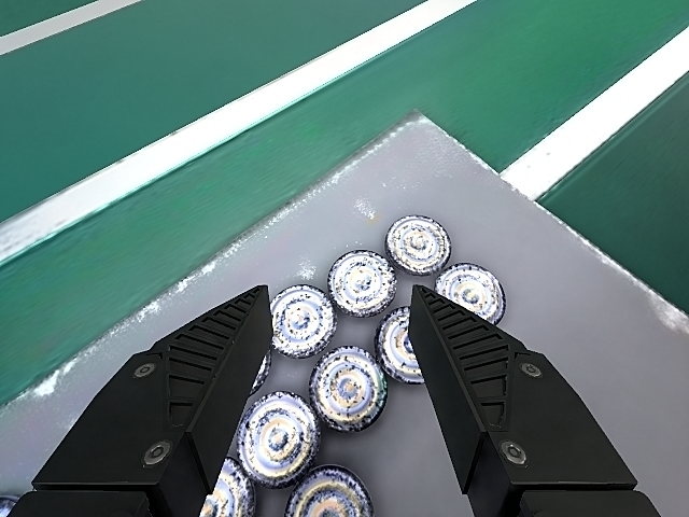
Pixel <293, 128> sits 257 mm from the camera.
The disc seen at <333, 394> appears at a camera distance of 158 mm.
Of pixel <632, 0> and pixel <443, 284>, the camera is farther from pixel <632, 0>.
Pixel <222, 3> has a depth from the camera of 338 mm.
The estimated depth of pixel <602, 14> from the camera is 318 mm.
